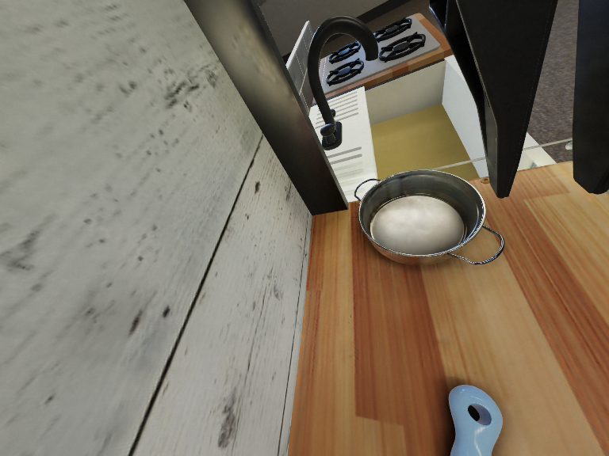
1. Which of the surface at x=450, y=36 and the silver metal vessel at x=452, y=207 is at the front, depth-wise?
the surface at x=450, y=36
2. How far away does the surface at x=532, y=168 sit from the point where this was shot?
18.7 cm
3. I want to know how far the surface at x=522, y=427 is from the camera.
10.9 cm
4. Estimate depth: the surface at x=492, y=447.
10.2 cm
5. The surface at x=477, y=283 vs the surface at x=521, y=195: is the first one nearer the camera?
yes
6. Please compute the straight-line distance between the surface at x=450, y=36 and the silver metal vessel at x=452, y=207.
14.2 cm
